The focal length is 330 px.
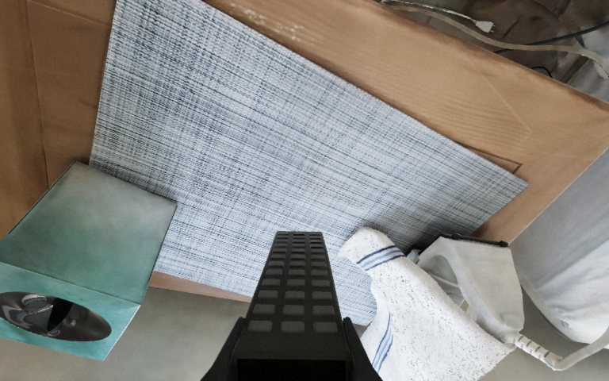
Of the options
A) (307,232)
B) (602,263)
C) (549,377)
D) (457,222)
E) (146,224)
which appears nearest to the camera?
(307,232)

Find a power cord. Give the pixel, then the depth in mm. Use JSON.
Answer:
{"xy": [595, 56], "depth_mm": 346}

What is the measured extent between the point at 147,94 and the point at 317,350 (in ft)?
0.880

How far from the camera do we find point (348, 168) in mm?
355

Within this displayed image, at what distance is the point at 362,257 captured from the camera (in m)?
0.424

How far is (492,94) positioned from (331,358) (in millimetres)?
297

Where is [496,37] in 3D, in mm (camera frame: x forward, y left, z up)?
(867, -508, 405)

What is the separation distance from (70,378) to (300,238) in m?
0.378

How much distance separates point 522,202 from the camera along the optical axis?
15.69 inches

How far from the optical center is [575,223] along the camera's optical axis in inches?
26.47

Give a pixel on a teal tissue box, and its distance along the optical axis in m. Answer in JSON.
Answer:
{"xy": [114, 228], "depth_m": 0.303}

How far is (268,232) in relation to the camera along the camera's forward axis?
1.334ft

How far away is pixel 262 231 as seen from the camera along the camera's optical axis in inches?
15.95

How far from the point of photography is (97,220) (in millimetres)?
299

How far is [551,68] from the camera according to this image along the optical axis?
0.925m

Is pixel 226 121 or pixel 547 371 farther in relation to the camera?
pixel 547 371

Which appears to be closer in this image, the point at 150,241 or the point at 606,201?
the point at 150,241

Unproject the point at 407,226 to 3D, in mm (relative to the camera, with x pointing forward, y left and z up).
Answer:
(413, -131, -46)

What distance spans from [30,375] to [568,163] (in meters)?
0.683
